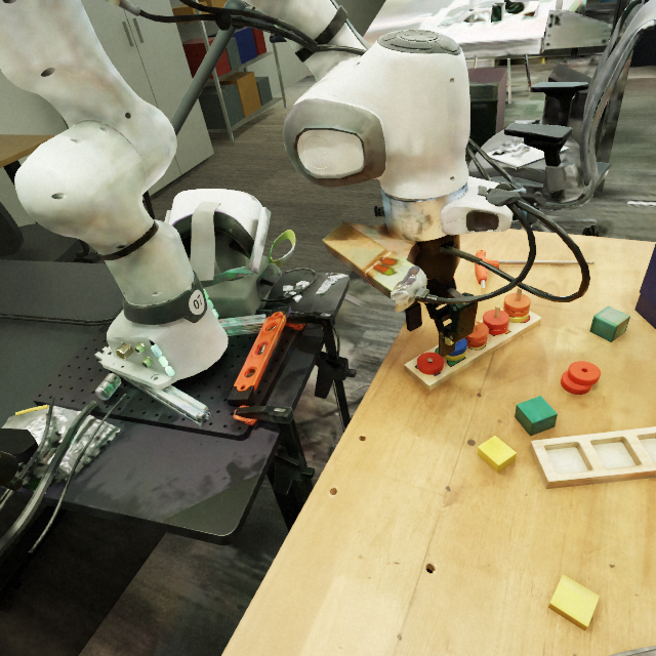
How far away from the viewer does the red disc at pixel (438, 362) sit? (Unit: centimeters) -> I'd say 65.2cm.
How far off is the chair at pixel (566, 192) from whoever took this picture? (Unit: centimeters) -> Somewhere near 188.2cm.
Estimate the distance between the camera and the green block at pixel (526, 411). (Unit: centimeters) -> Approximately 56.7cm.
Say whether the wooden tray at pixel (623, 451) is located less than 90cm from the camera that shot this. -> yes
